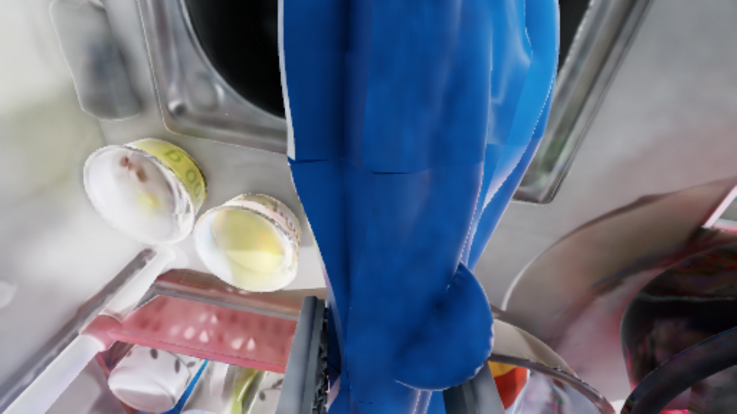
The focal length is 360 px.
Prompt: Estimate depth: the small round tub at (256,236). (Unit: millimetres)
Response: I'd estimate 388 millimetres.

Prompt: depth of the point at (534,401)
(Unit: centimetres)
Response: 48.5 centimetres, roughly.

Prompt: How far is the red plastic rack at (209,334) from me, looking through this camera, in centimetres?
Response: Estimated at 38.3 centimetres.

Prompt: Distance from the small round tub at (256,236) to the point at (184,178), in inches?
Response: About 3.6 inches, straight-line.

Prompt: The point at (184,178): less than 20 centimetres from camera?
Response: no

